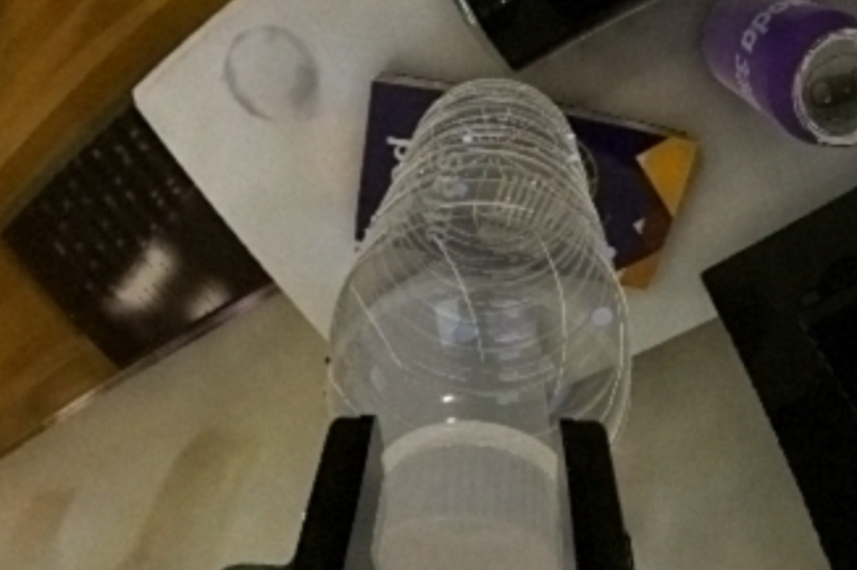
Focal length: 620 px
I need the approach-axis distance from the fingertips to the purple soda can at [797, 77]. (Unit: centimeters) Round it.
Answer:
17 cm more.
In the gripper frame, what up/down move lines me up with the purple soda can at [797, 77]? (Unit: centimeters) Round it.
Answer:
It's 3 cm up.
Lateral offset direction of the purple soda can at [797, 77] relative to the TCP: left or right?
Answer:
Pretty sure it's right.
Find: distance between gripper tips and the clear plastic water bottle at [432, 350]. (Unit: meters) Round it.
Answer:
0.02 m, roughly.
